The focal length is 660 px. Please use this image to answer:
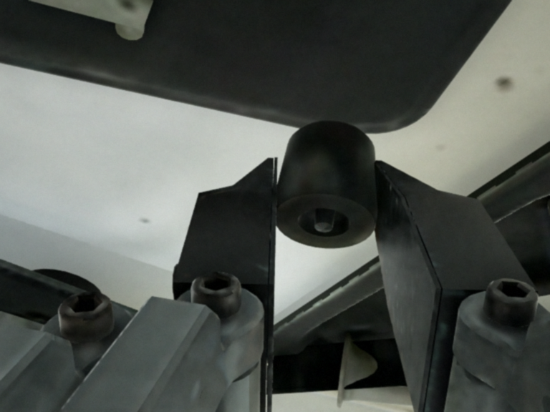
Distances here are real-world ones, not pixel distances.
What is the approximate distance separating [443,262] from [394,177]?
0.115 feet

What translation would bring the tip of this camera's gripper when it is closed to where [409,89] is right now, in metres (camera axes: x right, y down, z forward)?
(0.025, -0.023, 0.034)

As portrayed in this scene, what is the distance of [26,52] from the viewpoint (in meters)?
0.16

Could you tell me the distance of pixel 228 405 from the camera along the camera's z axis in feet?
0.23

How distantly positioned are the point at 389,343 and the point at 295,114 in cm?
16.3

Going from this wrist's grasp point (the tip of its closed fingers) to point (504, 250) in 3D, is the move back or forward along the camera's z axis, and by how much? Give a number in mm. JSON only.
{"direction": "back", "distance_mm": 50}

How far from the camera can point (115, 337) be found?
0.213 ft

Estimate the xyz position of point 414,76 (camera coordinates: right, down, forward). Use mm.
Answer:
(35, -33, 165)

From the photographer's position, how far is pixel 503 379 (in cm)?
6.6

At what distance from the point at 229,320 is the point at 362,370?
246 mm

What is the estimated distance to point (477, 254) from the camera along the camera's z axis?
8.4 centimetres

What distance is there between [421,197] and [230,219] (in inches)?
1.18

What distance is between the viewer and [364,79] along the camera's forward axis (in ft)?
0.55

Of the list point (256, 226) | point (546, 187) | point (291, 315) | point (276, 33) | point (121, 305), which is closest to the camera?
point (256, 226)

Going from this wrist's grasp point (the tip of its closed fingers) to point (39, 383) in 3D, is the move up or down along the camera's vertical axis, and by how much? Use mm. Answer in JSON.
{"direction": "down", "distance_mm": 21}

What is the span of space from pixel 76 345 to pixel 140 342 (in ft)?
0.05

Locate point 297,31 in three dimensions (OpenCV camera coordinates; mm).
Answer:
(5, -41, 154)

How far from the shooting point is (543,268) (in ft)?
0.79

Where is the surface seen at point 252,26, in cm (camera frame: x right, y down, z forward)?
(-0.5, -4.2, 15.3)

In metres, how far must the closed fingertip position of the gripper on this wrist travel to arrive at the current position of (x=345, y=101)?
0.04

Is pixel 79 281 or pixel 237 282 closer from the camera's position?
pixel 237 282

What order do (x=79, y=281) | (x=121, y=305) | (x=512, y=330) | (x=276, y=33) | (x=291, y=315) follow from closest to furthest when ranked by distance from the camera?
(x=512, y=330), (x=276, y=33), (x=121, y=305), (x=79, y=281), (x=291, y=315)

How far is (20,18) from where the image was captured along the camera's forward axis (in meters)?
0.15

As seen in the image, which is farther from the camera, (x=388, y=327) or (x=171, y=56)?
(x=388, y=327)

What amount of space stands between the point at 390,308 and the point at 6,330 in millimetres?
66

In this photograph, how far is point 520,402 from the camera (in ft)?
0.21

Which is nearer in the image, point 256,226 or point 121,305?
point 256,226
